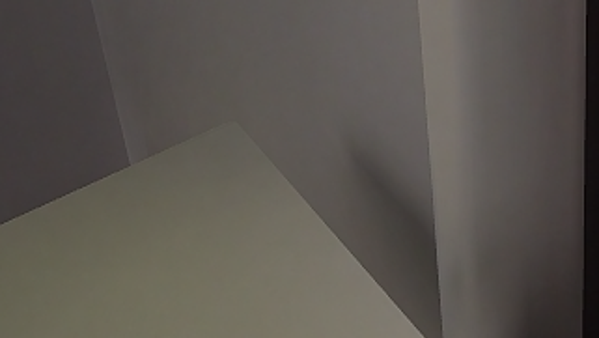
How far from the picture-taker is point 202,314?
71.6cm

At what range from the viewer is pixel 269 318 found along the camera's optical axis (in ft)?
2.330

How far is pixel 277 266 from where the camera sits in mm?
734

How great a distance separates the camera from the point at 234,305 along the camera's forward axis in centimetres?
71.9

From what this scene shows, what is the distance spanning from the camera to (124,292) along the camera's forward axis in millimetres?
732

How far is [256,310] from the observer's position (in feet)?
2.344

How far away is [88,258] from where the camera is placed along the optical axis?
752 mm

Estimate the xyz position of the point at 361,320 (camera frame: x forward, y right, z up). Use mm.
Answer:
(704, 27, -65)

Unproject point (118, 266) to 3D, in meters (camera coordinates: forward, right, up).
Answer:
(0.746, -0.083, -0.045)

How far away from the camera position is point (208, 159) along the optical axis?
795 mm

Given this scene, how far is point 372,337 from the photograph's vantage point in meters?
0.696
